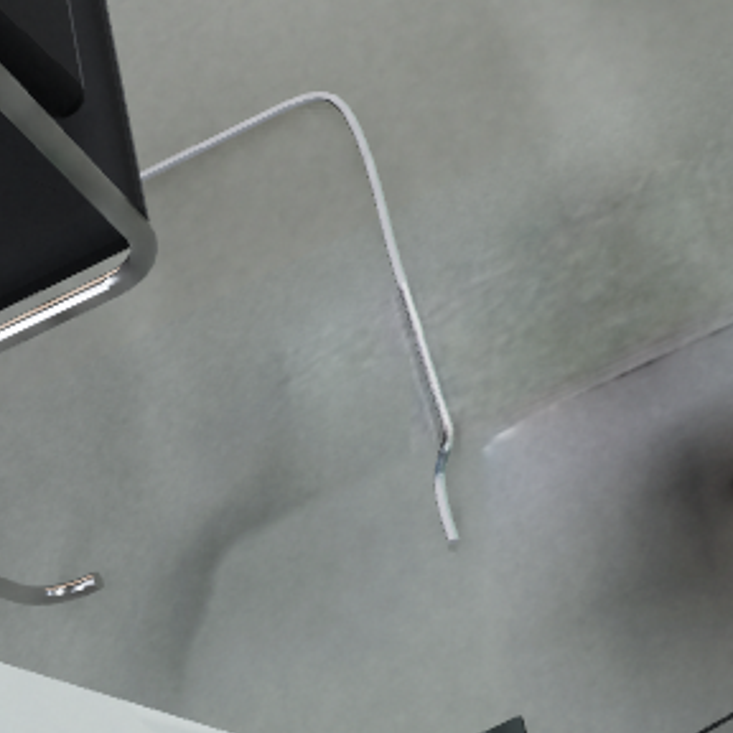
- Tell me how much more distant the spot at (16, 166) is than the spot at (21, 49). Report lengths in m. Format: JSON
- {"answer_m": 0.225}
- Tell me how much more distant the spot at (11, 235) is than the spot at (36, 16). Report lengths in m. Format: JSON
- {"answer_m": 0.165}
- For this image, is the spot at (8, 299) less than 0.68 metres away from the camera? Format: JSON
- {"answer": false}
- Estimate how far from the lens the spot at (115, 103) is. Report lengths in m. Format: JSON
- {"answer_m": 1.115}
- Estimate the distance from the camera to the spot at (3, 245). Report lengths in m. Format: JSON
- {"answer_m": 1.081}
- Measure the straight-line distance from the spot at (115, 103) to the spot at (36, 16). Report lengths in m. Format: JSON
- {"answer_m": 0.199}
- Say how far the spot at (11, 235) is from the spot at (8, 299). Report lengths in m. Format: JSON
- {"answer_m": 0.049}
